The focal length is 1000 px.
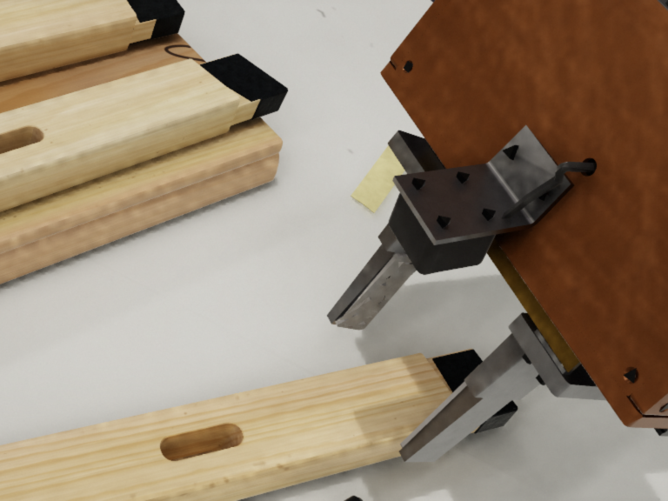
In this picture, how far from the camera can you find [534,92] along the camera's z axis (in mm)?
308

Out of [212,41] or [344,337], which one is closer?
[344,337]

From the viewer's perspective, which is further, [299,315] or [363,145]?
[363,145]

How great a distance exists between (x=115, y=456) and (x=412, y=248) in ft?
0.422

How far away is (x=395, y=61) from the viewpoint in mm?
353

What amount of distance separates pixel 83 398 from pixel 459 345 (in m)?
0.165

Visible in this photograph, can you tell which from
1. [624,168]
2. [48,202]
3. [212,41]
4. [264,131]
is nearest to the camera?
[624,168]

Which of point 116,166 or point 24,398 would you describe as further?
point 116,166

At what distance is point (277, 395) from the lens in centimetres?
37.6

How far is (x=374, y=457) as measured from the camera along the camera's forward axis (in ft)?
1.257

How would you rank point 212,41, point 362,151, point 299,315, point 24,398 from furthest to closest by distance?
point 212,41 > point 362,151 > point 299,315 > point 24,398

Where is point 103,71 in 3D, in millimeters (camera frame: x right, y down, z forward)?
(-108, -84, 471)

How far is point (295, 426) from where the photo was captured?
368 mm

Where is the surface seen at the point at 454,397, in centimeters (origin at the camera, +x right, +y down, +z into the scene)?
(4.0, 4.9, 33.1)

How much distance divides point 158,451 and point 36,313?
0.300 ft

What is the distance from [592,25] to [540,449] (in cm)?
19.2

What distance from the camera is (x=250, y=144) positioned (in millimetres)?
461

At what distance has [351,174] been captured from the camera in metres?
0.507

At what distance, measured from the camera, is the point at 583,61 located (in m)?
0.297

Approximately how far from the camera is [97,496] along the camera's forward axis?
0.330 metres

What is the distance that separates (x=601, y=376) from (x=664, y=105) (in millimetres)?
77

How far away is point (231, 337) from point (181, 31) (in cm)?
21.3

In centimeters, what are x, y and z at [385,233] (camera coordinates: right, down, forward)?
(1.8, -0.6, 35.7)
